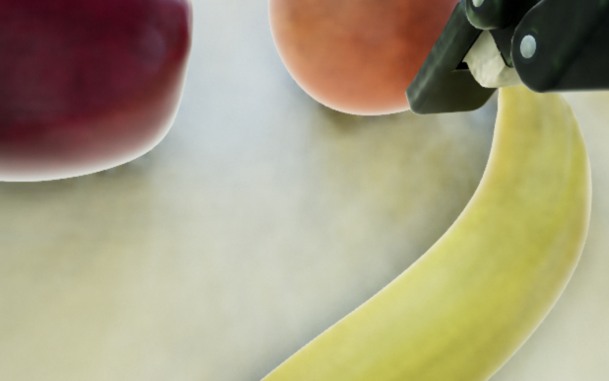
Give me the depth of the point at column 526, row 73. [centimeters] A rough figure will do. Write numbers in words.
Eleven centimetres.
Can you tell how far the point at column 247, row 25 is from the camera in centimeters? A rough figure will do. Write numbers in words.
Twenty-three centimetres.
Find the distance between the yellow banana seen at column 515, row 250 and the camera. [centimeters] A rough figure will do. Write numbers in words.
Sixteen centimetres.
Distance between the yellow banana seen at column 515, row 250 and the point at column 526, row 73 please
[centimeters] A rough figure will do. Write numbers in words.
Seven centimetres.
